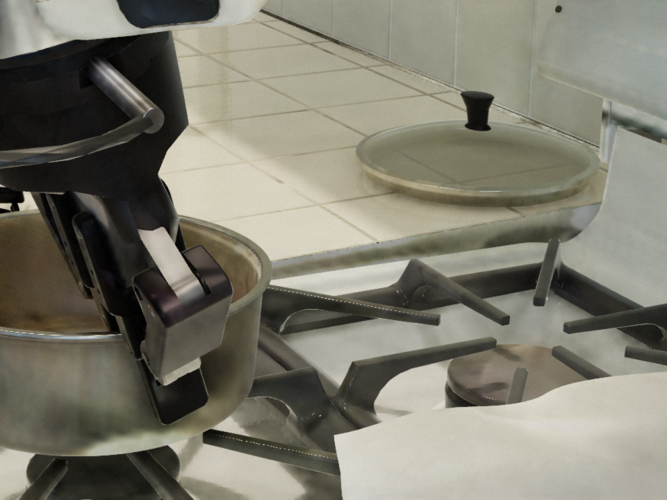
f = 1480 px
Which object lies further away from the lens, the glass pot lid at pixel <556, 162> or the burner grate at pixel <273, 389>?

glass pot lid

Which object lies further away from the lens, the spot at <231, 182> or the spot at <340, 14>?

spot at <340, 14>

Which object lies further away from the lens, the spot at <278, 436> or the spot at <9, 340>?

spot at <278, 436>

